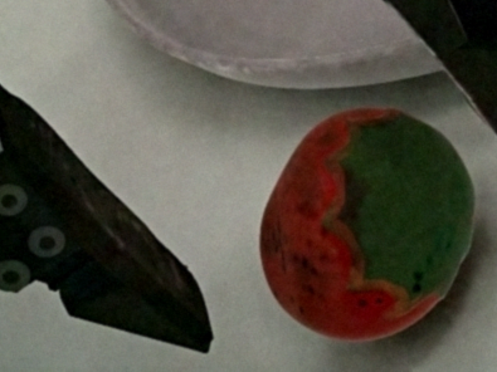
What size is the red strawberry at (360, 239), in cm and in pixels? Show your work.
Actual size ≈ 4.5 cm
Endpoints: (313, 330), (422, 120)
Size in the image = √((422 - 313)² + (330 - 120)²) = 237 px
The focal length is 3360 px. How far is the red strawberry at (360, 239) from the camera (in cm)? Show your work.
Depth = focal length × actual size / size in the image = 3360 × 4.5 / 237 = 63.8 cm
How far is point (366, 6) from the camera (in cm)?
72.0
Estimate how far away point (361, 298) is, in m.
0.62
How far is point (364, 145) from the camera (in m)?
0.62
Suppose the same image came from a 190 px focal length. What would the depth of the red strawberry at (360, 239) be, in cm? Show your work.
Depth = focal length × actual size / size in the image = 190 × 4.5 / 237 = 3.6 cm
